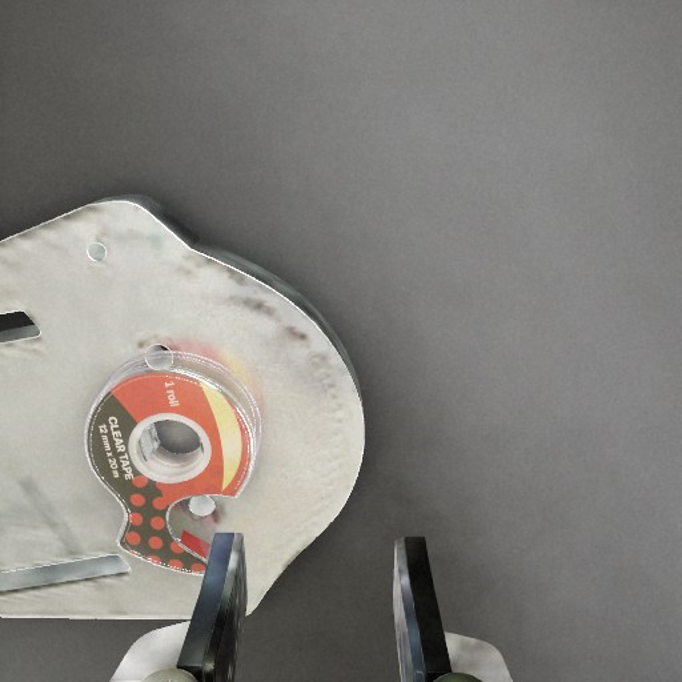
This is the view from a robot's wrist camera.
Measured from the fingertips, the point at <608, 328> is 168 millimetres away.
The point at <677, 268> lies to the gripper's right.
Along the gripper's pointing direction, the point at <580, 255> lies ahead of the fingertips by 121 millimetres.
In the left-right direction, the point at <580, 255> is displaced from the claw by 99 millimetres right.
Depth-wise, along the approach, the point at <677, 268> lies in front of the fingers by 122 millimetres.
